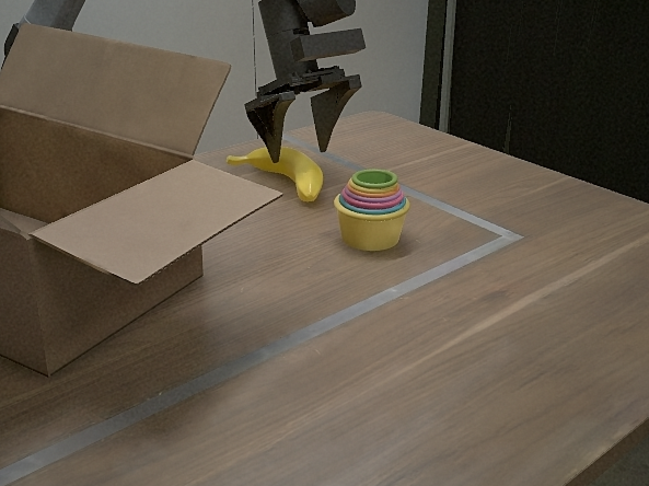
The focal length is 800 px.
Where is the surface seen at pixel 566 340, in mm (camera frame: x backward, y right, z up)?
(-741, 225, -91)

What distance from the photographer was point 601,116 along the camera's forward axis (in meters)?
2.28

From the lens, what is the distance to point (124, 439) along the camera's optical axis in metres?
0.61

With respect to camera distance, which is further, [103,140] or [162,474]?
[103,140]

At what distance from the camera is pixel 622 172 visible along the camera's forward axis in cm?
230.4

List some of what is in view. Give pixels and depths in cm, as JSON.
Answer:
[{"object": "pink stacking cup", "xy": [368, 205], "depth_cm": 86.9}, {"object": "large yellow stacking cup", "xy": [359, 226], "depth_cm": 87.8}, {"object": "brown cardboard box", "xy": [108, 219], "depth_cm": 65.0}, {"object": "yellow banana", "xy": [299, 165], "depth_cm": 104.5}, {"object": "green stacking cup", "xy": [370, 181], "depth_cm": 91.2}, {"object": "teal stacking cup", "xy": [340, 198], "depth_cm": 89.7}]

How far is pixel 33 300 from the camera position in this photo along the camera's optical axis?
0.64 meters

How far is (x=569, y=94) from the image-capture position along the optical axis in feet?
7.71

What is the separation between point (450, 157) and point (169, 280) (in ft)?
1.77

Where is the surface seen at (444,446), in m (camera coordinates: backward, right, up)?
(-0.609, 0.092, -0.155)

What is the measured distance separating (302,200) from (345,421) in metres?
0.43

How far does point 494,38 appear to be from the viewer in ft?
8.18

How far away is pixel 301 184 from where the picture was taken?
39.50 inches

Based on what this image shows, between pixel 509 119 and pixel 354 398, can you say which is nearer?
pixel 354 398

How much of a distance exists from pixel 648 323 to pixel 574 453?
224mm

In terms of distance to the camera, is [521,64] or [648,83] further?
[521,64]

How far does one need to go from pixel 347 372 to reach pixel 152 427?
0.17m

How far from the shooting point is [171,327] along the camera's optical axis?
0.75 meters
